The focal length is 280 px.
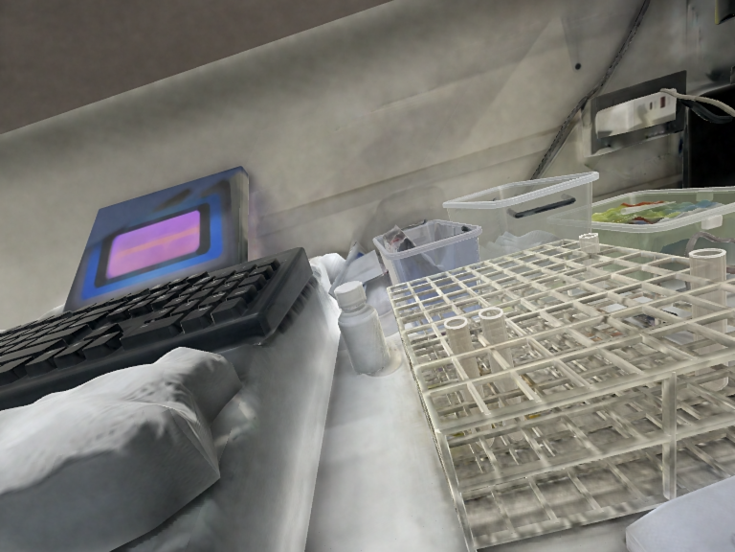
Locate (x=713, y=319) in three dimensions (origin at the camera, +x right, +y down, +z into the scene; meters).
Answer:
(0.140, 0.018, 0.113)

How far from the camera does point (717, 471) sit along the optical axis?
0.121 meters

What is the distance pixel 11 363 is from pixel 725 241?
485 mm

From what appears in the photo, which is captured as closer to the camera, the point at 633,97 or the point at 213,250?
the point at 213,250

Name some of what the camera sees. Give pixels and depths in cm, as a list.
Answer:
- cream test tube rack (648, 404): 15.8 cm
- white bottle (352, 323): 24.8 cm
- dark grey cable (627, 41): 37.9 cm

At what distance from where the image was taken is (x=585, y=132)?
397mm

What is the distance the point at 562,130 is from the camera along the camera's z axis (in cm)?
39.5

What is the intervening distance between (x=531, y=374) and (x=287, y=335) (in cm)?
17.7

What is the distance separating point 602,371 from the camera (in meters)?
0.139

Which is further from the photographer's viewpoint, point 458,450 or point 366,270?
point 366,270

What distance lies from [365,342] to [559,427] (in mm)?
148

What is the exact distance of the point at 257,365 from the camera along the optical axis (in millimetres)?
144

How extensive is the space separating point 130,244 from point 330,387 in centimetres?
33.3

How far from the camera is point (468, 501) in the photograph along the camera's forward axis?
5.39 inches

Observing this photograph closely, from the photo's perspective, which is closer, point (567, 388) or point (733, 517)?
point (733, 517)

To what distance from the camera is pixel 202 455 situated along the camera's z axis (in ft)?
0.295

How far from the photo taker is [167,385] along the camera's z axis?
0.336ft

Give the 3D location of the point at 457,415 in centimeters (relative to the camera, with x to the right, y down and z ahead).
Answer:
(5.8, 8.9, 17.8)
